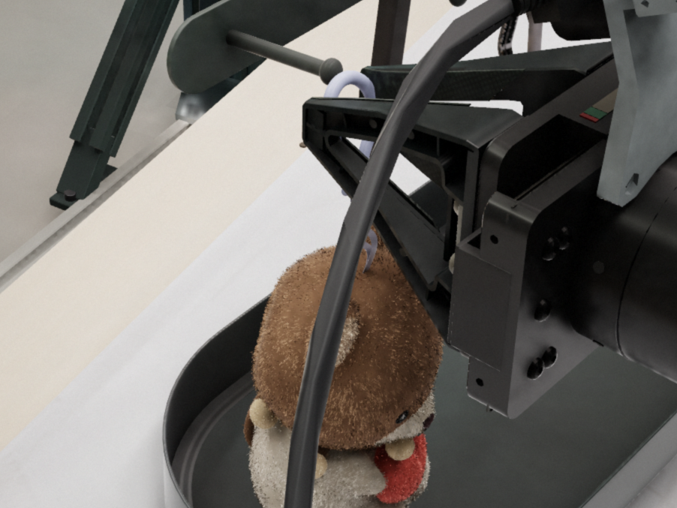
> How far from the camera would you say the surface at <89, 464> is, in mm? Digits only.
628
> Is the surface at <346, 91> farther from the camera than the surface at <621, 12>? (yes/no)
yes
> I'd like the distance from the camera to the surface at <444, 48>. Use mm. Digits only.
363
> From the camera, how far is the surface at <30, 270>, in mm? Digits only.
750
> Work out how far the surface at <103, 269> is from the camera's viewpoint. Use mm. Digits only.
752
